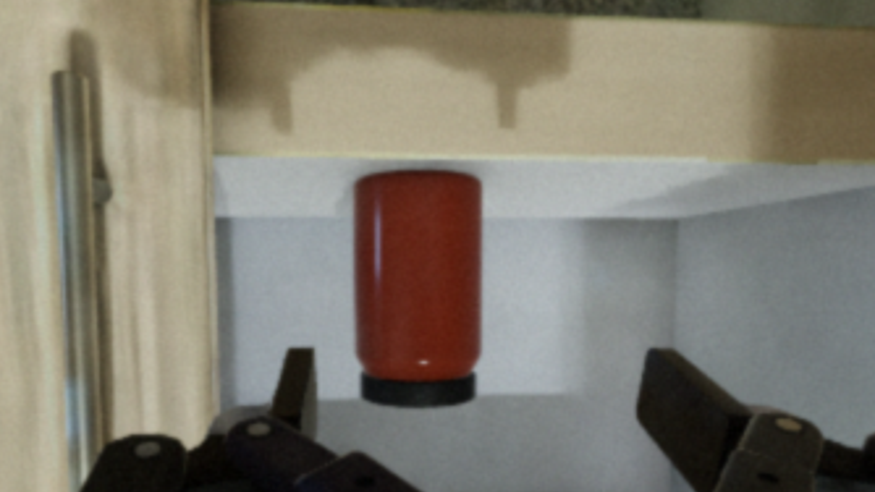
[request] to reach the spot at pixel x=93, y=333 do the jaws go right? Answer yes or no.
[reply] No
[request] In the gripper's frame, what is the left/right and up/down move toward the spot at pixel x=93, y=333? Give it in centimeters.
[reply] Left 13.4 centimeters / down 1.3 centimeters
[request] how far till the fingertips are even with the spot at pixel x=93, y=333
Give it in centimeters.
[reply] 5.8 centimeters
